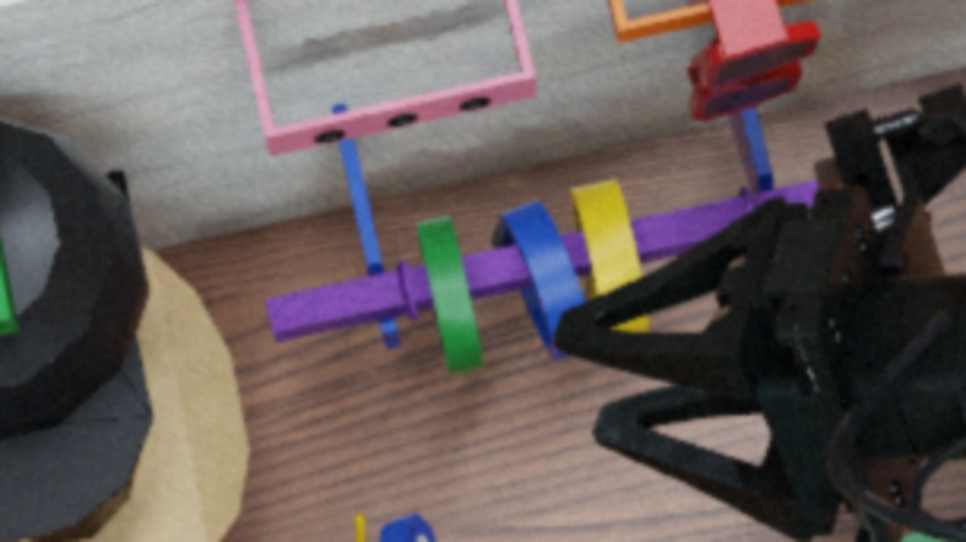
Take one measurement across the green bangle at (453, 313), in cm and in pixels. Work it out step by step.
Real span ≈ 6.1 cm
Endpoints: (433, 219), (467, 373)
Span in pixels = sqrt((467 - 433)^2 + (373 - 219)^2) = 158 px
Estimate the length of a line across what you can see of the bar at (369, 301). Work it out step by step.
Real span ≈ 6.3 cm
Endpoints: (269, 326), (430, 286)
Span in pixels = sqrt((430 - 269)^2 + (326 - 286)^2) = 166 px
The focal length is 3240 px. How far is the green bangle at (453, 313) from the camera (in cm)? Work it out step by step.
Depth = focal length * real span / span in pixels = 3240 * 6.1 / 158 = 125.1 cm
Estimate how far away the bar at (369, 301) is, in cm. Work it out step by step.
Depth = focal length * real span / span in pixels = 3240 * 6.3 / 166 = 123.0 cm
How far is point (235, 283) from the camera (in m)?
1.373
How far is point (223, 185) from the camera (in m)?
1.319
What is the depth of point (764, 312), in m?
0.984
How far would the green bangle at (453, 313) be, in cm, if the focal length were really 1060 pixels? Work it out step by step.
Depth = focal length * real span / span in pixels = 1060 * 6.1 / 158 = 40.9 cm
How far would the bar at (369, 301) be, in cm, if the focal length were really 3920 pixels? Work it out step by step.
Depth = focal length * real span / span in pixels = 3920 * 6.3 / 166 = 148.8 cm
